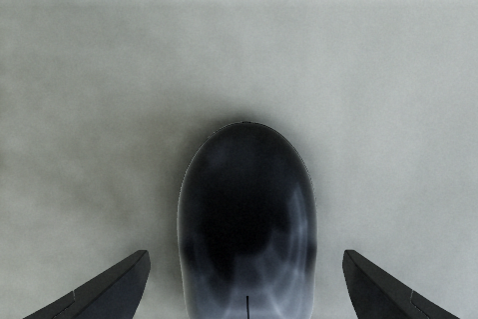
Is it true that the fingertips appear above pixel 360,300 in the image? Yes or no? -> Yes.
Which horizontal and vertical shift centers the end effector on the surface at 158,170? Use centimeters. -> 3.8 centimeters to the left and 3.6 centimeters up, then it's aligned.
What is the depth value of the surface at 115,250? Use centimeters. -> Roughly 15.4 centimeters from the viewpoint.
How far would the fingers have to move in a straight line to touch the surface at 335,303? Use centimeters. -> About 6.5 centimeters from the surface at 335,303.
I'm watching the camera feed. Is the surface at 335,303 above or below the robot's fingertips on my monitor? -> The surface at 335,303 appears below the robot's fingertips in the picture.
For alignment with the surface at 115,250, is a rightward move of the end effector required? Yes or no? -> no
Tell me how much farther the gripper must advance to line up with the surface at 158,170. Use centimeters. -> 1.3 centimeters.
